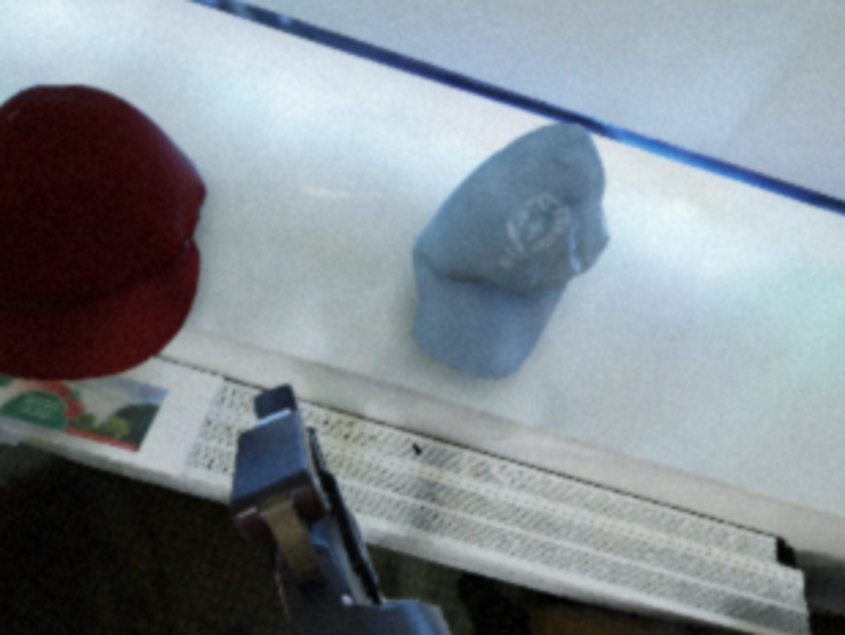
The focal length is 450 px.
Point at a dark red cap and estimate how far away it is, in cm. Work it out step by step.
Pixel: (110, 192)
Edge pixels: (64, 380), (91, 85)
Size in pixels = sqrt((91 - 64)^2 + (380 - 85)^2) = 296 px
Actual size: about 22.9 cm
Depth = focal length * actual size / size in pixels = 450 * 22.9 / 296 = 34.8 cm
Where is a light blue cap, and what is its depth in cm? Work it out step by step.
Pixel: (466, 313)
Edge pixels: (430, 355), (590, 134)
Size in pixels = sqrt((590 - 430)^2 + (355 - 134)^2) = 273 px
Actual size: about 23.1 cm
Depth = focal length * actual size / size in pixels = 450 * 23.1 / 273 = 38.1 cm
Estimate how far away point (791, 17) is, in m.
0.390
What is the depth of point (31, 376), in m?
0.349
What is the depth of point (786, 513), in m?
0.504
